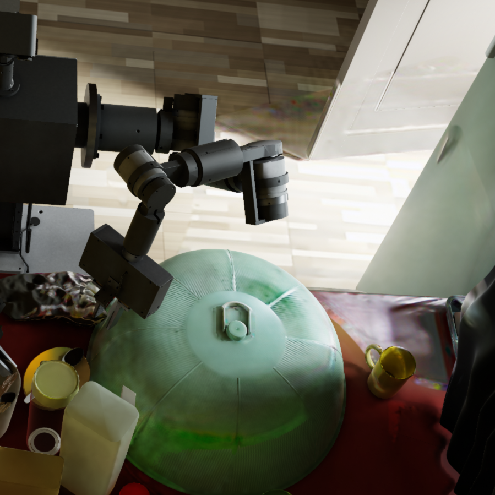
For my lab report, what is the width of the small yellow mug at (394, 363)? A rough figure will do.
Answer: 0.1 meters
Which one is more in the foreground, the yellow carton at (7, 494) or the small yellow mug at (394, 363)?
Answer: The yellow carton
